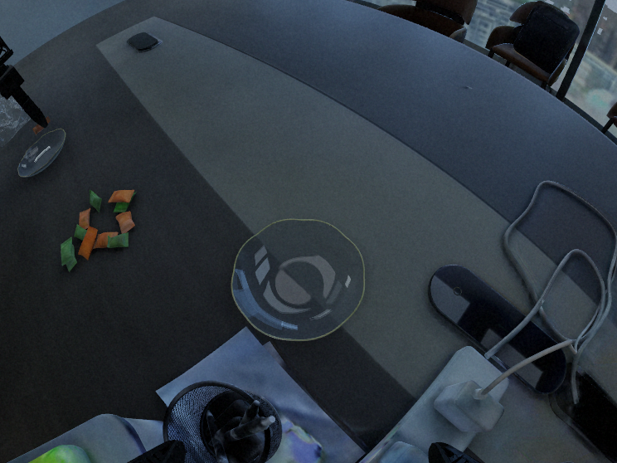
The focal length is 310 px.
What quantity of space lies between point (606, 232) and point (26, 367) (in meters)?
1.007

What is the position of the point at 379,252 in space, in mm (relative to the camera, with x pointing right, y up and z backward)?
(91, -27, -393)

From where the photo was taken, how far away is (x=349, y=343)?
333mm

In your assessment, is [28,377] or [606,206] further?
[606,206]

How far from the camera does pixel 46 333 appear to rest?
1.093ft

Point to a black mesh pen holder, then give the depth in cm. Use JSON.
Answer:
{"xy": [259, 450], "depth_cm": 21.7}

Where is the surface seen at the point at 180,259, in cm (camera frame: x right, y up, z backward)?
(-17.4, -3.7, -39.7)

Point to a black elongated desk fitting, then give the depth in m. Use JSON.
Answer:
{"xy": [593, 420], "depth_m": 0.234}

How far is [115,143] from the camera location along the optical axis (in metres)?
0.547

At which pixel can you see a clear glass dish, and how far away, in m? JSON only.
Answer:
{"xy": [313, 282], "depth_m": 0.369}

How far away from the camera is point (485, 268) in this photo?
1.223 feet

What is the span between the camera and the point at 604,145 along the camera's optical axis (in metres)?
0.527

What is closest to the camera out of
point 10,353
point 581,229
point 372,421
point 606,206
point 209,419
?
point 209,419

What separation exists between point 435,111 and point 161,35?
0.973m

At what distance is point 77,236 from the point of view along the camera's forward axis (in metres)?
0.412

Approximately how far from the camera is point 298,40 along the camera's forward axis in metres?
0.752

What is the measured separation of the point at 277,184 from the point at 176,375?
0.299 meters

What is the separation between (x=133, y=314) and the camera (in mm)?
355

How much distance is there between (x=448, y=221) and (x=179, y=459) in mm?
423

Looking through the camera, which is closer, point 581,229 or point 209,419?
point 209,419
